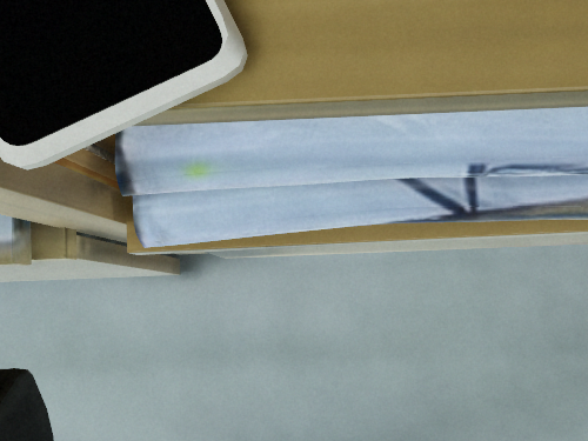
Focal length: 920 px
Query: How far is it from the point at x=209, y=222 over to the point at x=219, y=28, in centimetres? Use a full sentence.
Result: The straight-line distance between the point at x=209, y=222 and the point at x=219, y=28 is 35.0 cm.
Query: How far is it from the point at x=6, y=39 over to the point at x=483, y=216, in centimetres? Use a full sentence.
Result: The straight-line distance between the point at x=6, y=39 and the point at x=483, y=216 is 39.3 cm.
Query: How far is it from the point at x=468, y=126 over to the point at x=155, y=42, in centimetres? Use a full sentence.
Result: The straight-line distance between the point at x=468, y=126 and the point at x=155, y=42 is 31.4 cm.
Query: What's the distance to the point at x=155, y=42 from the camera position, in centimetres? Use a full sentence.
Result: The distance between the lens and the point at x=155, y=42 is 26.7 cm.
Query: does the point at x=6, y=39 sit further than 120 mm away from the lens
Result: Yes.
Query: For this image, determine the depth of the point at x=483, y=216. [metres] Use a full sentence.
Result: In camera coordinates, the point at x=483, y=216 has a depth of 0.602 m.
